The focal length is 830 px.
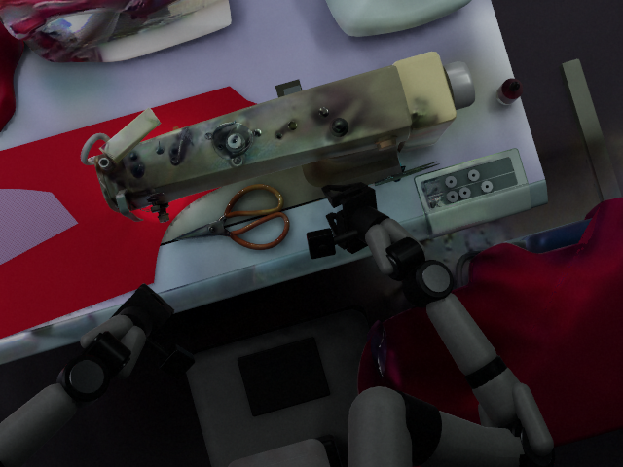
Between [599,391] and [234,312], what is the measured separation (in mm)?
907

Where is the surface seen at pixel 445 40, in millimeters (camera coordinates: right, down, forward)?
(246, -355, 1526)

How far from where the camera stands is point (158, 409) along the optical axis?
7.399ft

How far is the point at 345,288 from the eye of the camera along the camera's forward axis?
226.8 centimetres

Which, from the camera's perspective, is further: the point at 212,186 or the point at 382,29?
the point at 382,29

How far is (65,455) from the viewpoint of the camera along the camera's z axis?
2251mm

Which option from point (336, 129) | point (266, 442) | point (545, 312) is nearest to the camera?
point (336, 129)

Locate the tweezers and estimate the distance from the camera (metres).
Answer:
(408,171), 1.508 metres

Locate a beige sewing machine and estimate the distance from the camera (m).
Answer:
(312, 150), 1.283 m

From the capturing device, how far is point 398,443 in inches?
41.45

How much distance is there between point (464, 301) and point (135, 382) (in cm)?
95.1

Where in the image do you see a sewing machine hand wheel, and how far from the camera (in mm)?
(458,85), 1292 mm

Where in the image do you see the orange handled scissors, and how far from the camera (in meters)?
(206,231), 1.503 meters

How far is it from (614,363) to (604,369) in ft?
0.09

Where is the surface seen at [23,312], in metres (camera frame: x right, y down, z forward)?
(-0.520, 0.143, 1.503)

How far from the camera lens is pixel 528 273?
72.49 inches

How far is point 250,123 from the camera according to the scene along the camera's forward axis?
50.24 inches

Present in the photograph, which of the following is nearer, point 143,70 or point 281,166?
point 281,166

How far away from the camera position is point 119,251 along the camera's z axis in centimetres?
150.7

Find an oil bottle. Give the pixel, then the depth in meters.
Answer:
(506, 94), 1.464 meters

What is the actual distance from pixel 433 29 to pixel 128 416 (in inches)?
53.01

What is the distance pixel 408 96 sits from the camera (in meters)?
1.29
